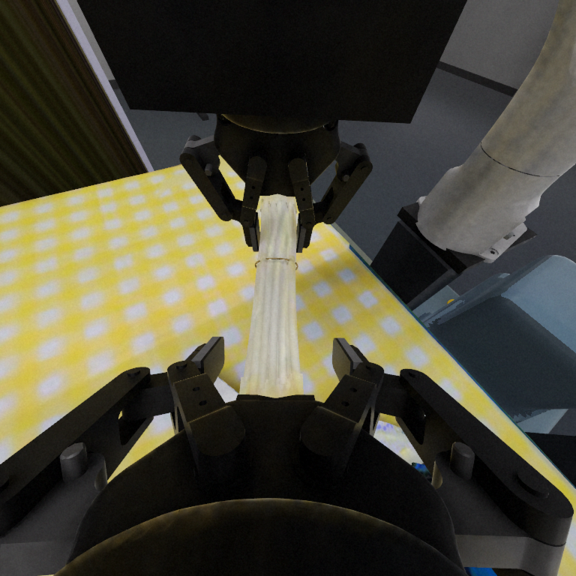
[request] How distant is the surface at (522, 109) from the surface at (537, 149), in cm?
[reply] approx. 5.2 cm
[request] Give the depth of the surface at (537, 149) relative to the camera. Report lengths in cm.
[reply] approx. 25.3 cm
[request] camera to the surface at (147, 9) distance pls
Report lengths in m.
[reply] approx. 0.049 m
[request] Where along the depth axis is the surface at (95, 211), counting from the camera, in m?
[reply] approx. 0.419 m
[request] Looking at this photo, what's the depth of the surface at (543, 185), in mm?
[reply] approx. 283 mm
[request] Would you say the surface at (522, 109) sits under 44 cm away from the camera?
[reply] yes
